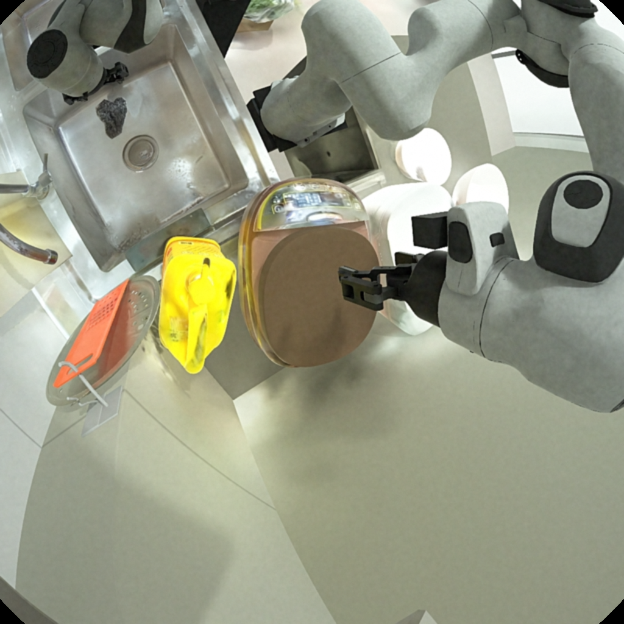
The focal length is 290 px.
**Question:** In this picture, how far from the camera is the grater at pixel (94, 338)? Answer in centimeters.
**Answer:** 30.4

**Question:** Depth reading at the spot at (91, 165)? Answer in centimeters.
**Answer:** 60.6

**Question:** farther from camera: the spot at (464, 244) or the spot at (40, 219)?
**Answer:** spot at (40, 219)

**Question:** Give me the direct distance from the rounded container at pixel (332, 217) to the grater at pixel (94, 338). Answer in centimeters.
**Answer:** 41.7

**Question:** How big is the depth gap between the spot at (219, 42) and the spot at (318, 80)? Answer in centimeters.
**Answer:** 29.1

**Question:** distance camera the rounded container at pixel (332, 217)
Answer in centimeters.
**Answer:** 49.0

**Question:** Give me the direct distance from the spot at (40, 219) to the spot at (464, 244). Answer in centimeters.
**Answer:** 74.7

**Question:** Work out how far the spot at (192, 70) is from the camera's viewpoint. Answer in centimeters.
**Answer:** 48.6

